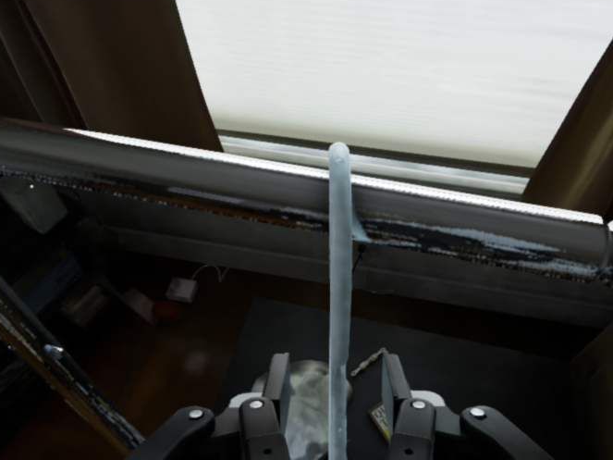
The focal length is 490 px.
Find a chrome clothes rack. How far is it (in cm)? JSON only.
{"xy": [474, 229], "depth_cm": 14.7}
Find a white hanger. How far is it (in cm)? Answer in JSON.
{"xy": [337, 267], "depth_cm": 14.6}
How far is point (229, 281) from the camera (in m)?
2.025
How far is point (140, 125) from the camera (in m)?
1.255
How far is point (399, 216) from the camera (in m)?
0.150
